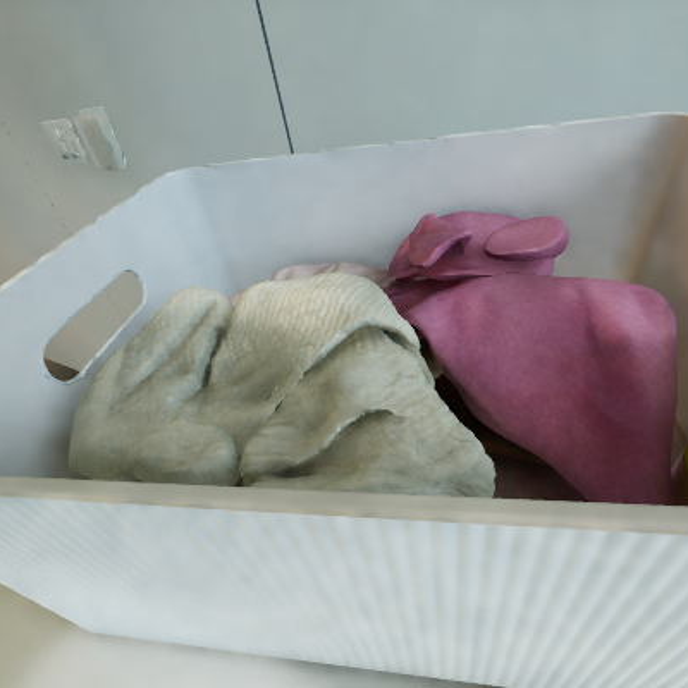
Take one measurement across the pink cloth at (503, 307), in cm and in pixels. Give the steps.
True size ≈ 18.1 cm
Opposite edges: (408, 235), (672, 434)
Size in the image = √((672 - 408)² + (434 - 235)²) = 331 px
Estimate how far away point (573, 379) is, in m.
0.21
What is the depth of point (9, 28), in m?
0.97
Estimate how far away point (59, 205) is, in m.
1.34
